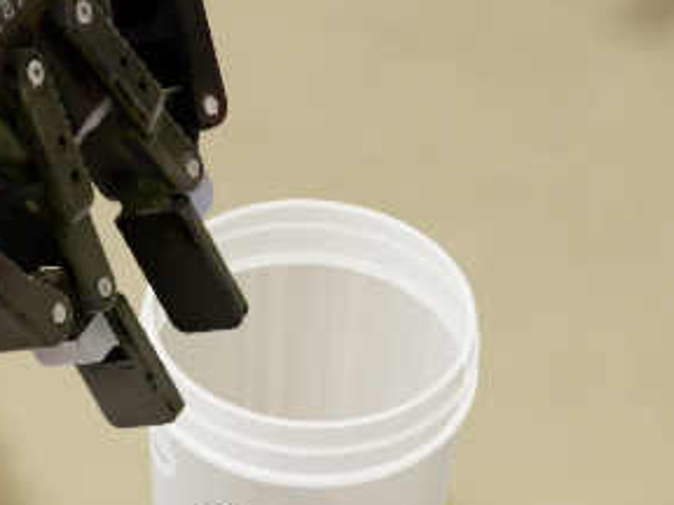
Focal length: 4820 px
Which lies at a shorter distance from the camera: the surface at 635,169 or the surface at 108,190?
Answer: surface at 108,190
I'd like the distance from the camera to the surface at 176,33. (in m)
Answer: 1.2
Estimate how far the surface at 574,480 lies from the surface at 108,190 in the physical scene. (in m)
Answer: 0.3
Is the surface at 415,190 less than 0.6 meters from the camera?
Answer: Nope.
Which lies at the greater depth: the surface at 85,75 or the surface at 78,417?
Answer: surface at 78,417
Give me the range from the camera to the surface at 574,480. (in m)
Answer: 1.4
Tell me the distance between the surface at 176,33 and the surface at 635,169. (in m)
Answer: 0.4
